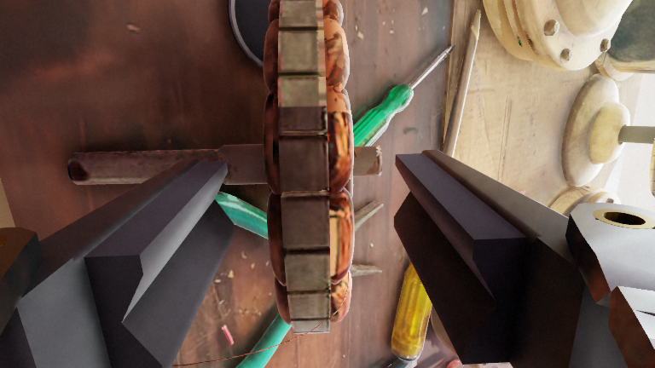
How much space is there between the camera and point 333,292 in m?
0.109

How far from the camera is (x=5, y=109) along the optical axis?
139 millimetres

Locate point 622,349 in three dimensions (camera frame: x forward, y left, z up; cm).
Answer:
(2.9, -2.3, -1.3)

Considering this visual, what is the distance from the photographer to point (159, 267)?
0.209ft

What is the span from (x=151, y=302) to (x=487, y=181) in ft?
0.214

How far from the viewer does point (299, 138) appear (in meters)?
0.090

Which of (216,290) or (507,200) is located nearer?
(507,200)

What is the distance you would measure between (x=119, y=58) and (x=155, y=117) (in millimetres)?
27

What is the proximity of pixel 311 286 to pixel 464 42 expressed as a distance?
248mm

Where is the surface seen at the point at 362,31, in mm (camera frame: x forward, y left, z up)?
(227, -21, 92)

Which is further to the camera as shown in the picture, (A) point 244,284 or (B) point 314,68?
(A) point 244,284

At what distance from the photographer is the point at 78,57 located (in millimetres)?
149

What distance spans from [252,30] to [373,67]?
0.280 feet

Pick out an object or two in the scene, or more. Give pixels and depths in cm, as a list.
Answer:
- green screwdriver (377, 123): 23.2 cm
- cream disc (601, 110): 41.6 cm
- motor core (297, 32): 9.7 cm

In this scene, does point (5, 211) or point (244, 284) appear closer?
point (244, 284)

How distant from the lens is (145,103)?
0.166 m

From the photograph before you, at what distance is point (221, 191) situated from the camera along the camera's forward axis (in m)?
0.197

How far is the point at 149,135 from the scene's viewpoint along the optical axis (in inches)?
6.71
